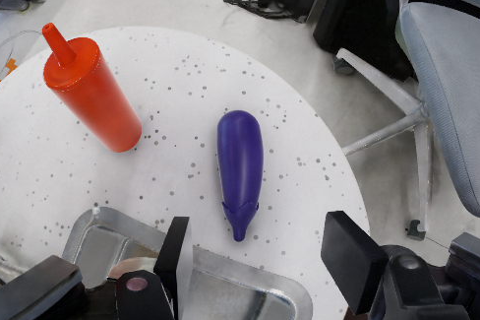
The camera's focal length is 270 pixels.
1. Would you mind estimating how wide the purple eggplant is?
Roughly 2.6 cm.
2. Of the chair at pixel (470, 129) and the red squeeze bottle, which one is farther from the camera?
The chair.
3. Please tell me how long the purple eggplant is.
Roughly 8.6 cm.
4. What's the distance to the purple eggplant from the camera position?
Roughly 16.6 cm.
